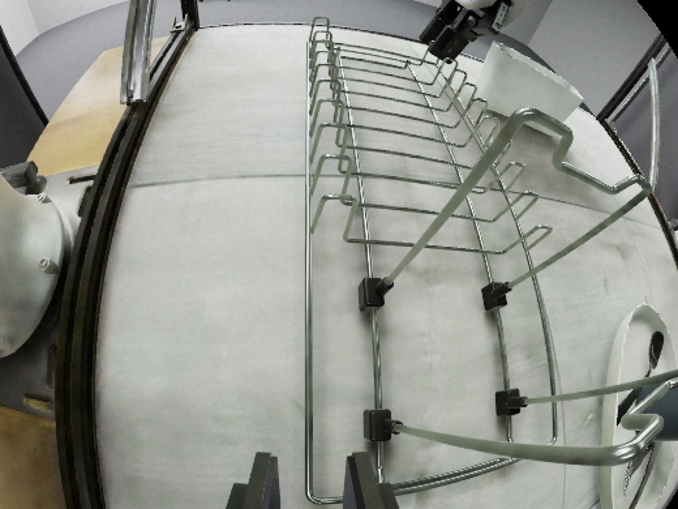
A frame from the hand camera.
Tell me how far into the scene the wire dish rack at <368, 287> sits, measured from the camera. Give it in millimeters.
150 mm
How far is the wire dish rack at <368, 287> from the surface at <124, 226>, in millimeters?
159 mm
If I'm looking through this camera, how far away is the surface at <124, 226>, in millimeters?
156 mm
